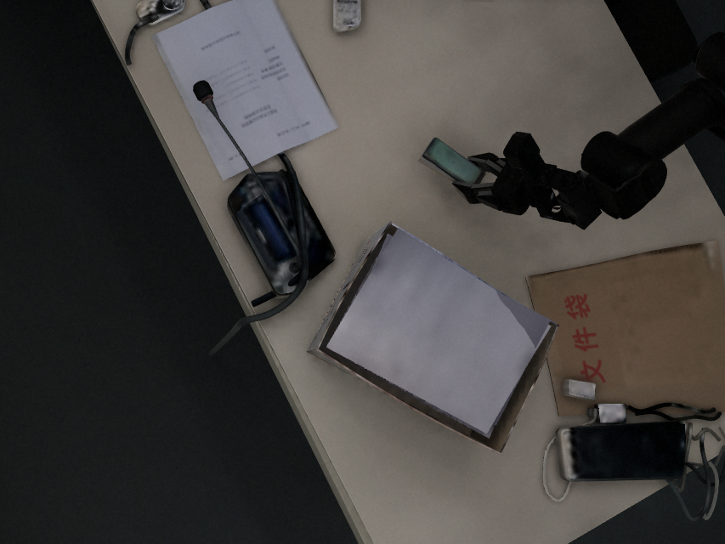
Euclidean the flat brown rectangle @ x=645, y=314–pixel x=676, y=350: 0.08 metres.
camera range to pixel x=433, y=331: 1.68 metres.
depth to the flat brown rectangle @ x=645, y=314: 1.96 metres.
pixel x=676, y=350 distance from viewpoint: 1.96 metres.
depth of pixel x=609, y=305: 1.95 metres.
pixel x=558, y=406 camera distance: 1.91 metres.
